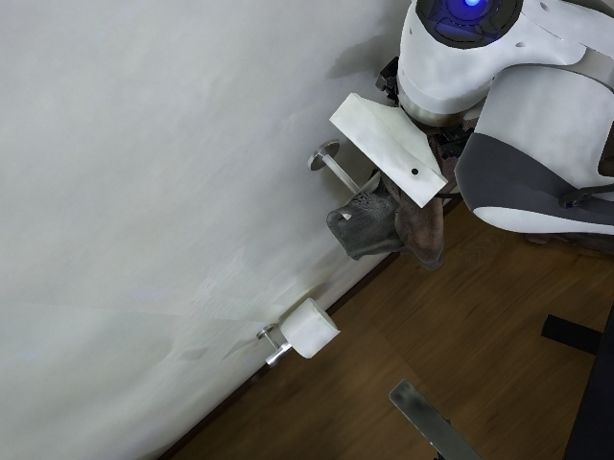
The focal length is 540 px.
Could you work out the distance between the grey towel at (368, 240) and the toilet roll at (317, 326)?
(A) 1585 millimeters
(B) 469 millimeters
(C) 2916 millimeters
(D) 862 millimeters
(B) 469 millimeters
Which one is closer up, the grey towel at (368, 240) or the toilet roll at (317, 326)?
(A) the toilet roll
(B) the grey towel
(B) the grey towel
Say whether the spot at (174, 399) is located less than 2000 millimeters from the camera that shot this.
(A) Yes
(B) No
(A) Yes
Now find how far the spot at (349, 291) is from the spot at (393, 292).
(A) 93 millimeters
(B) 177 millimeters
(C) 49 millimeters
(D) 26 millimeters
(B) 177 millimeters
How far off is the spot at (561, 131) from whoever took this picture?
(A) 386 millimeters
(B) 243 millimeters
(A) 386 millimeters
